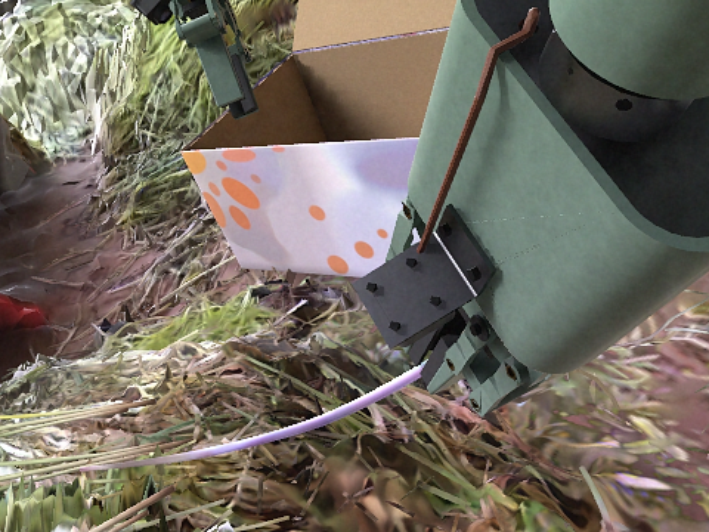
Of the pale stalk near (412, 376) and the surface at (563, 209), the one in front from the camera's view is the surface at (563, 209).
Seen from the camera, the surface at (356, 84) lies at a depth of 125 centimeters.
Seen from the camera, the surface at (653, 77) lies at a depth of 15 centimeters.
The distance from the camera to the surface at (529, 517) is 53 centimeters.
Between the surface at (426, 34) and the surface at (516, 216), the greater distance from the camera belongs to the surface at (426, 34).
The direct distance between the pale stalk near (412, 376) and the surface at (347, 24) works out to 96 centimeters.
The depth of the surface at (347, 24) is 121 centimeters.
